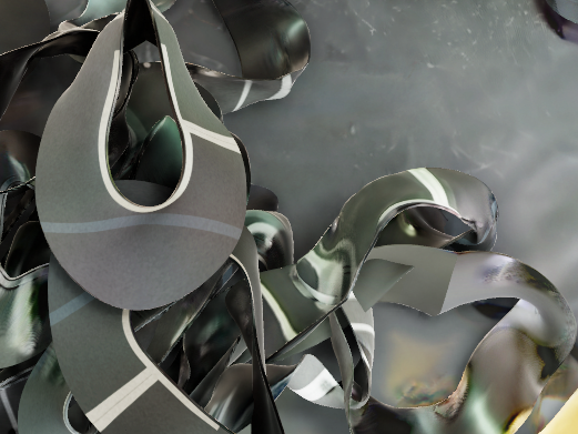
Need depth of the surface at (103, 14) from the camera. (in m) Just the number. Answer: 2.35
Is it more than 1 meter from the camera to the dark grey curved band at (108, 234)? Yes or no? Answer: Yes.
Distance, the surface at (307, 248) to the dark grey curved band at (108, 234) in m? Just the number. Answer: 0.22
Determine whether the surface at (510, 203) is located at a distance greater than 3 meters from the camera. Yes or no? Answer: No.
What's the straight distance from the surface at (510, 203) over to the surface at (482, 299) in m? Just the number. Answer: 0.10
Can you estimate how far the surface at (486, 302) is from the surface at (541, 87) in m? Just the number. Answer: 0.20
